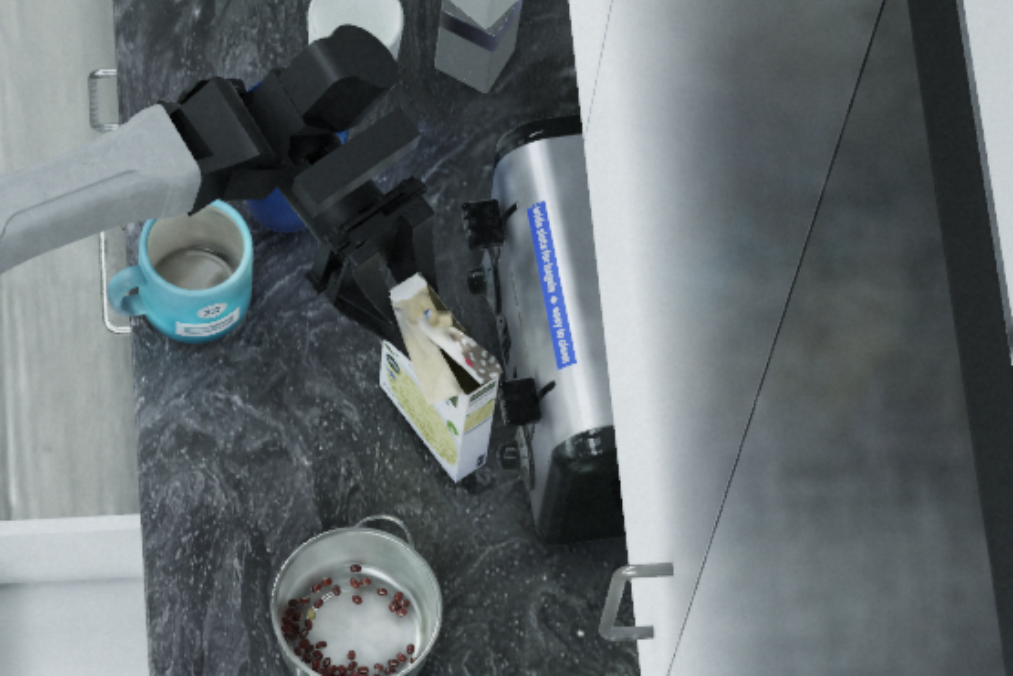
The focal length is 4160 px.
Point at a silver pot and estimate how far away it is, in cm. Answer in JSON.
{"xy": [305, 563], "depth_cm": 296.5}
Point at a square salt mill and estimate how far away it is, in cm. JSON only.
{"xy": [457, 39], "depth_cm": 311.6}
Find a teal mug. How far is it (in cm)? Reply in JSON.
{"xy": [208, 282], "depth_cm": 308.4}
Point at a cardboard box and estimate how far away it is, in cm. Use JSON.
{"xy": [462, 417], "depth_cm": 290.2}
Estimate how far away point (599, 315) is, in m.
2.884
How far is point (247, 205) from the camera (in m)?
3.104
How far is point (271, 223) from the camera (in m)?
3.092
